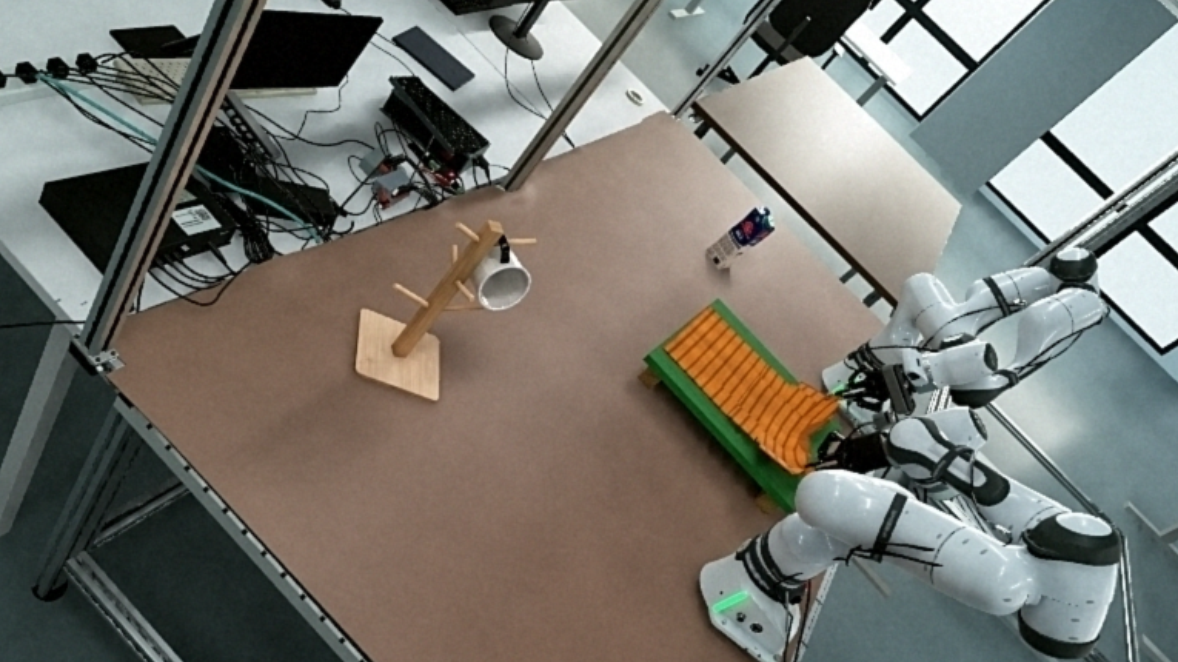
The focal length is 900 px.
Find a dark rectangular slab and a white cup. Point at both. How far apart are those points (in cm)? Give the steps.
Dark rectangular slab: at (458, 77), depth: about 244.0 cm
White cup: at (498, 277), depth: about 158.1 cm
Gap in the image plane: about 65.0 cm
Depth gap = 244.0 - 158.1 = 85.9 cm
Distance = sqrt(gap in the image plane^2 + depth gap^2) = sqrt(65.0^2 + 85.9^2) = 107.7 cm
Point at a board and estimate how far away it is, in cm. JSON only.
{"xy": [763, 465], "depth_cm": 198.5}
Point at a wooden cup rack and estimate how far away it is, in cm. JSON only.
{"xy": [408, 354], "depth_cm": 165.7}
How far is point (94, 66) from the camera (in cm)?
160.1
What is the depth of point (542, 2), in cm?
274.4
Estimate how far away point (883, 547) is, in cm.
142.2
